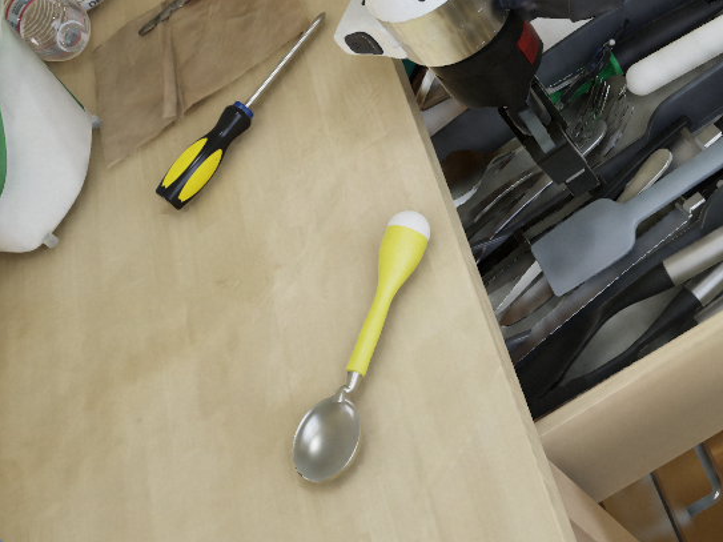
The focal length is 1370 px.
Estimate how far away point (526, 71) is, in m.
0.920
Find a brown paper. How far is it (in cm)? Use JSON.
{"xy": [144, 84], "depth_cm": 117.7}
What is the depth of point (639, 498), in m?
1.131
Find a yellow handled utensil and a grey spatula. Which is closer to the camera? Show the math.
Yellow handled utensil: at (330, 441), depth ≈ 83.2 cm
Grey spatula: at (583, 235), depth ≈ 104.5 cm
Comparison: 83.2 < 104.5
Closer: yellow handled utensil
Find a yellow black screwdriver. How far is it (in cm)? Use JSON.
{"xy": [177, 183], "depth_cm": 103.3}
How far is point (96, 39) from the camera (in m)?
1.271
